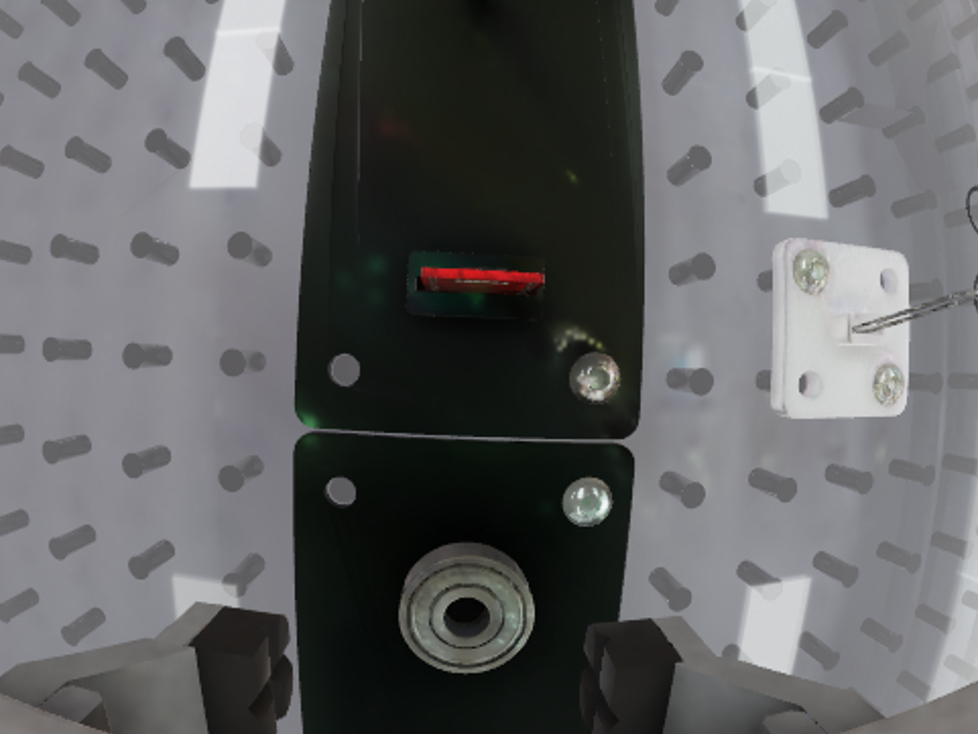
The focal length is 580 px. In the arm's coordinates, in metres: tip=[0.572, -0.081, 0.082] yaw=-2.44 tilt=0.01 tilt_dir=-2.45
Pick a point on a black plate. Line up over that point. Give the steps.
Black plate: at (446, 53)
Going straight down, the gripper lands at: (437, 628)
Gap right in the image ≈ 0.000 m
Gap up in the image ≈ 0.113 m
Image right, in the arm's axes = (cos(yaw), sin(yaw)) = (cos(-2.44), sin(-2.44)) = (-0.764, -0.645)
Image up, in the arm's axes = (-sin(yaw), cos(yaw)) = (0.645, -0.764)
Move = gap right × image right + gap up × image up = 0.000 × (-0.764, -0.645) + 0.113 × (0.645, -0.764) = (0.073, -0.086) m
Goal = tip + move = (0.572, -0.081) + (0.073, -0.086) = (0.645, -0.167) m
Length of the move = √(0.073² + (-0.086)²) = 0.113 m
Lined up already (within 0.02 m)? 0.113 ≥ 0.02, so no
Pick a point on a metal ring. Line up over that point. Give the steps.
Metal ring: at (499, 578)
Going straight down, the gripper lands at: (437, 628)
Gap right in the image ≈ 0.011 m
Gap up in the image ≈ 0.010 m
Image right, in the arm's axes = (cos(yaw), sin(yaw)) = (cos(-2.44), sin(-2.44)) = (-0.764, -0.645)
Image up, in the arm's axes = (-sin(yaw), cos(yaw)) = (0.645, -0.764)
Move = gap right × image right + gap up × image up = 0.011 × (-0.764, -0.645) + 0.010 × (0.645, -0.764) = (-0.002, -0.015) m
Goal = tip + move = (0.572, -0.081) + (-0.002, -0.015) = (0.570, -0.096) m
Length of the move = √((-0.002)² + (-0.015)²) = 0.015 m
Lined up already (within 0.02 m)? 0.015 < 0.02, so yes
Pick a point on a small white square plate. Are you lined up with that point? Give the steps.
Small white square plate: at (850, 289)
Going straight down, the gripper lands at: (437, 628)
Gap right in the image ≈ 0.093 m
Gap up in the image ≈ 0.064 m
Image right, in the arm's axes = (cos(yaw), sin(yaw)) = (cos(-2.44), sin(-2.44)) = (-0.764, -0.645)
Image up, in the arm's axes = (-sin(yaw), cos(yaw)) = (0.645, -0.764)
Move = gap right × image right + gap up × image up = 0.093 × (-0.764, -0.645) + 0.064 × (0.645, -0.764) = (-0.030, -0.109) m
Goal = tip + move = (0.572, -0.081) + (-0.030, -0.109) = (0.542, -0.190) m
Length of the move = √((-0.030)² + (-0.109)²) = 0.113 m
Lined up (within 0.02 m)? 0.113 ≥ 0.02, so no
